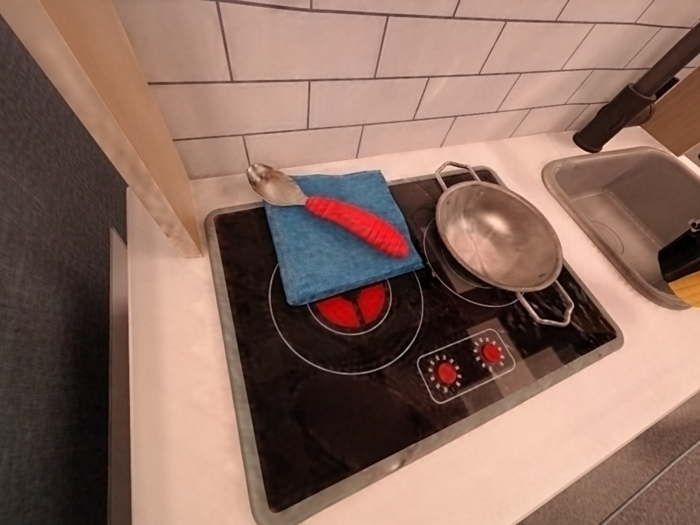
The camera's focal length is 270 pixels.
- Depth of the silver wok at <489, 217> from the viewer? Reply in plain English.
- From the lens, the silver wok at <489, 217> is about 23.5 cm away.
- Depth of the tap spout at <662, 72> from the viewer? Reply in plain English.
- From the lens, the tap spout at <662, 72> is about 26.9 cm away.
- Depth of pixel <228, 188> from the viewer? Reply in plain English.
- From the lens, pixel <228, 188> is about 22.0 cm away.
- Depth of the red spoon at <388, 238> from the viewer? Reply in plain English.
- From the lens, the red spoon at <388, 238> is about 19.0 cm away.
